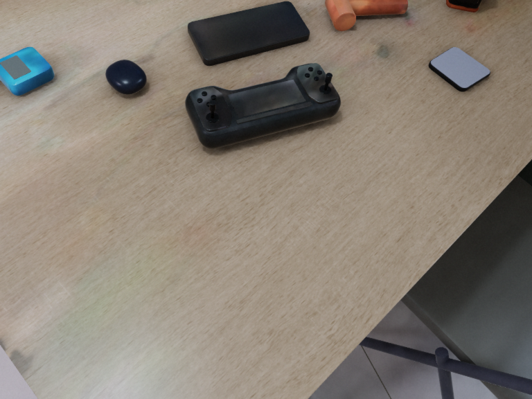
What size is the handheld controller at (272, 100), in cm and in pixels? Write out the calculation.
Physical span ≈ 19.1 cm
Opposite edges: (191, 122), (333, 85)
Span in the image = √((333 − 191)² + (122 − 85)²) = 147 px
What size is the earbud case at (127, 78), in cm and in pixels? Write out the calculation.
Physical span ≈ 5.1 cm
Opposite edges: (112, 63), (139, 90)
Span in the image = √((139 − 112)² + (90 − 63)²) = 38 px
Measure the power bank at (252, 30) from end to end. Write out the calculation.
Physical span ≈ 17.2 cm
Opposite edges: (194, 45), (301, 18)
Span in the image = √((301 − 194)² + (45 − 18)²) = 110 px
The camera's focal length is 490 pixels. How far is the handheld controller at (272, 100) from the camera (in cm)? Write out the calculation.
Distance = focal length × physical span / span in the image = 490 × 19.1 / 147 = 63.7 cm
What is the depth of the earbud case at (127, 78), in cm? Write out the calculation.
Distance = focal length × physical span / span in the image = 490 × 5.1 / 38 = 65.8 cm
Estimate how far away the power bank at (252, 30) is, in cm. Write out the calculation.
Distance = focal length × physical span / span in the image = 490 × 17.2 / 110 = 76.6 cm
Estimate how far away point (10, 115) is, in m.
0.625
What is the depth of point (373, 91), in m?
0.707
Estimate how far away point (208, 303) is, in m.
0.520
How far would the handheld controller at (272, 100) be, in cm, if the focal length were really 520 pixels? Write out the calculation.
Distance = focal length × physical span / span in the image = 520 × 19.1 / 147 = 67.6 cm
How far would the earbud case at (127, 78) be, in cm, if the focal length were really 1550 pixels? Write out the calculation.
Distance = focal length × physical span / span in the image = 1550 × 5.1 / 38 = 208.0 cm
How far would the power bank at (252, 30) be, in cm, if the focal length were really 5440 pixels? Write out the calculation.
Distance = focal length × physical span / span in the image = 5440 × 17.2 / 110 = 850.6 cm
